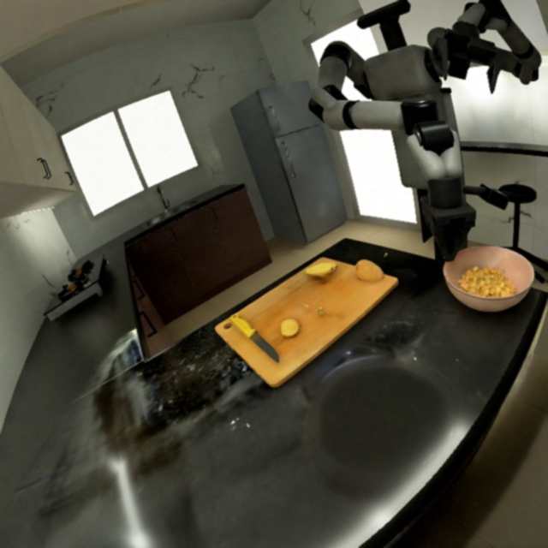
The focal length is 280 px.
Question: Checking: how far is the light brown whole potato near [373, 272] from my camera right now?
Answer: That's 0.554 metres.

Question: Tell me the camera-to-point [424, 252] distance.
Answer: Estimated at 2.126 metres.

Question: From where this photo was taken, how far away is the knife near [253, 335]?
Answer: Close to 0.529 metres.

